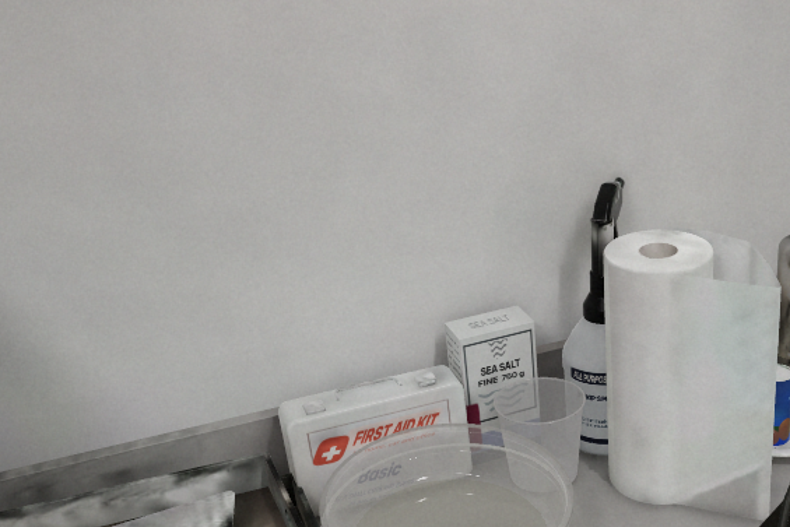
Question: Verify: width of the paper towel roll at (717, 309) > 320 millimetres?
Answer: No.

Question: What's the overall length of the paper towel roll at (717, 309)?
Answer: 302 millimetres.

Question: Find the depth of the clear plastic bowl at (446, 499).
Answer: 1252 millimetres.

